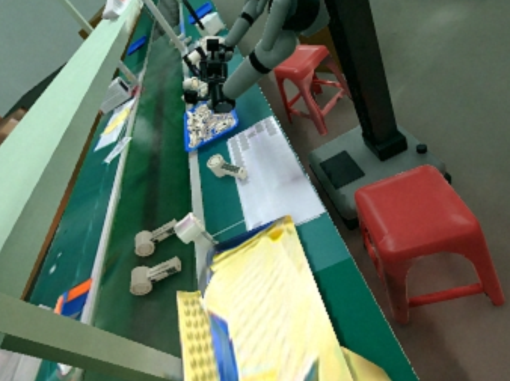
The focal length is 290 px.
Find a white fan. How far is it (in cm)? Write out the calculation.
Position in the image: (144, 279)
Edge pixels: (131, 283), (180, 269)
Size in pixels = sqrt((180 - 131)^2 + (283 - 269)^2) = 51 px
True size ≈ 14.3 cm
Depth = focal length * true size / size in pixels = 290 * 14.3 / 51 = 81.3 cm
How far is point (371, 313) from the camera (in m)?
0.534
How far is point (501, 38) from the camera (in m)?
1.688
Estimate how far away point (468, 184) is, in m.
1.278
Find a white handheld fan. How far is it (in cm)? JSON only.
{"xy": [219, 170], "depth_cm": 99.9}
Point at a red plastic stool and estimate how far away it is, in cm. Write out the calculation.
Position in the image: (399, 210)
Edge pixels: (399, 173), (445, 300)
Size in pixels = sqrt((445 - 399)^2 + (300 - 173)^2) = 135 px
True size ≈ 45.3 cm
Depth = focal length * true size / size in pixels = 290 * 45.3 / 135 = 97.3 cm
